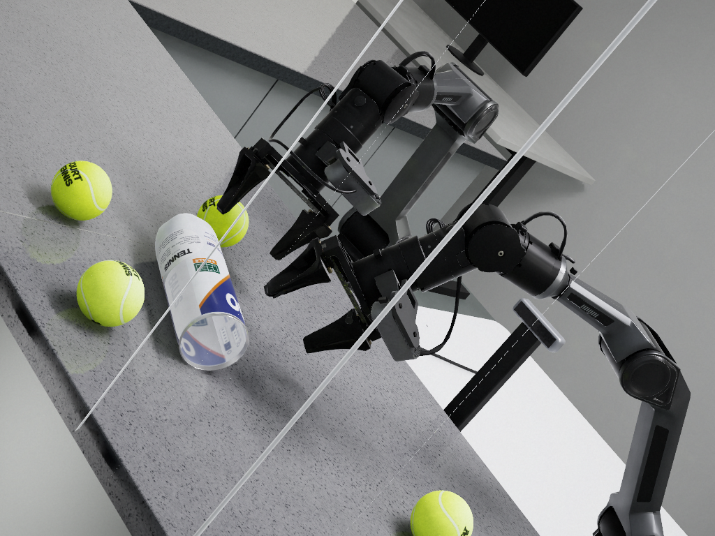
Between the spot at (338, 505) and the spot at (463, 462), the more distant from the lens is the spot at (463, 462).
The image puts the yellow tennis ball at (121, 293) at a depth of 1.18 meters.
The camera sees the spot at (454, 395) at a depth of 1.95 meters.
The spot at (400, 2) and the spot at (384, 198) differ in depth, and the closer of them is the spot at (400, 2).
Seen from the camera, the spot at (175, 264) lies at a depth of 1.32 meters.
